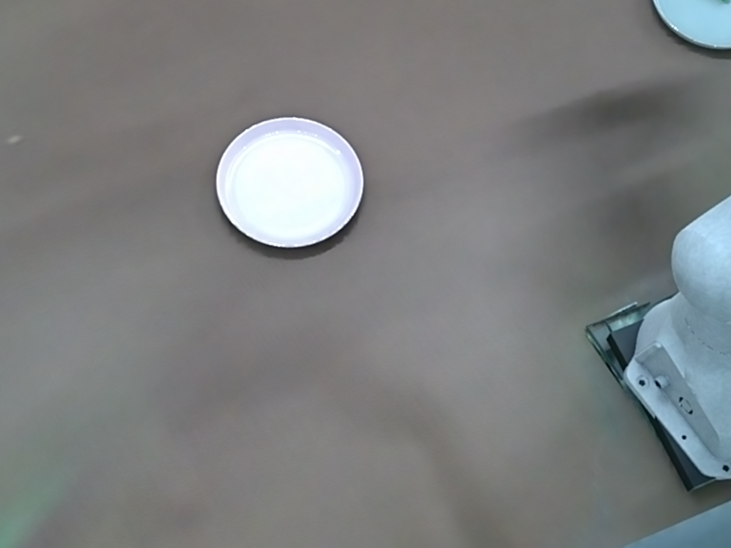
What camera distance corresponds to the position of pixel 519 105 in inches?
60.77

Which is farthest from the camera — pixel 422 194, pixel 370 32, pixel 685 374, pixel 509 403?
pixel 370 32

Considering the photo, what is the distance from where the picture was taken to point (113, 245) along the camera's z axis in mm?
1436

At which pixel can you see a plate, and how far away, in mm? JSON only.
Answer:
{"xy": [269, 191], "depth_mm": 1470}

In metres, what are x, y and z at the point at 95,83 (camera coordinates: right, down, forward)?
(-0.357, -0.253, 1.529)

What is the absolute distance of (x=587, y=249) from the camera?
1.463 m

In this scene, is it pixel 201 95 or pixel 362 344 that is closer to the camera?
pixel 362 344

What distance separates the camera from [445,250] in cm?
145.3

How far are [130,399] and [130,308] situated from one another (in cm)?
11.5

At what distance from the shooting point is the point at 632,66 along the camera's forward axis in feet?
5.175

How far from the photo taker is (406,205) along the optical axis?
1476 mm

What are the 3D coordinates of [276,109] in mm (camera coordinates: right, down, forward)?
(-118, -217, 1525)

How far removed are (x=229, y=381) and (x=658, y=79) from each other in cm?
71.2

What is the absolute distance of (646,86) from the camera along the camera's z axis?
1.565 metres

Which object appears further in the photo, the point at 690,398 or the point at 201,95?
the point at 201,95

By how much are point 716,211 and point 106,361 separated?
0.724 m

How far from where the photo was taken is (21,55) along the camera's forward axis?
5.055 feet

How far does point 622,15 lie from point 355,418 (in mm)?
694
